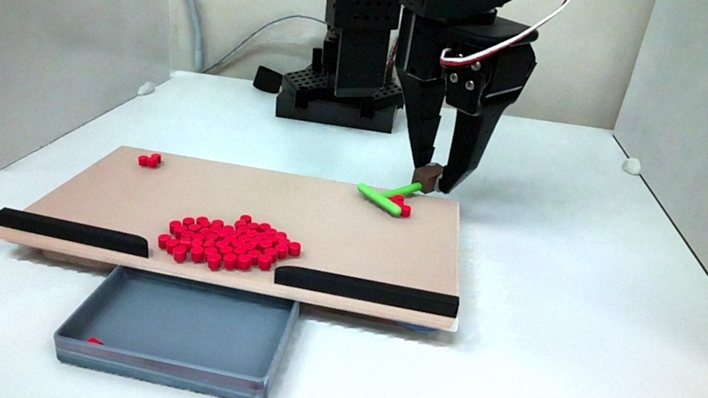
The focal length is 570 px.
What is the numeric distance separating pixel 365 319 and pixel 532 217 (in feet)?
0.516

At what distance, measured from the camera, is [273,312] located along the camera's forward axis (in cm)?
25.0

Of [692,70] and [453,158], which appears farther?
[692,70]

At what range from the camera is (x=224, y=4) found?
57.3 cm

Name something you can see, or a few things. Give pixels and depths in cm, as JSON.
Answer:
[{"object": "pale blue cable", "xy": [190, 2], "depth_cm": 56.5}]

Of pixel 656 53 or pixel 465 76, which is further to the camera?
pixel 656 53

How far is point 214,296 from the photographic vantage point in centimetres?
25.4

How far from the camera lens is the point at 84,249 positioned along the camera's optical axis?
252 millimetres

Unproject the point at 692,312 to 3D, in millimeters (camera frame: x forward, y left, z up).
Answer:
(291, -165, -56)

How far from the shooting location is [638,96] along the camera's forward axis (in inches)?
18.80

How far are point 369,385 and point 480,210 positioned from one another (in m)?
0.174

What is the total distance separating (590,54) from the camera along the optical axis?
54.3 cm

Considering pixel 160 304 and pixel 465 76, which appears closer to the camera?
pixel 160 304

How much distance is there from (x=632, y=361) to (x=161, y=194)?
0.240 meters

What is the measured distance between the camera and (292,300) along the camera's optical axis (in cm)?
25.0

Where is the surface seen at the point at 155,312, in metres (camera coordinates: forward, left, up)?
(0.241, 0.085, -0.048)

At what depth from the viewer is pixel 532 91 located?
0.566 metres

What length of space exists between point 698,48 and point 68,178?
412 millimetres
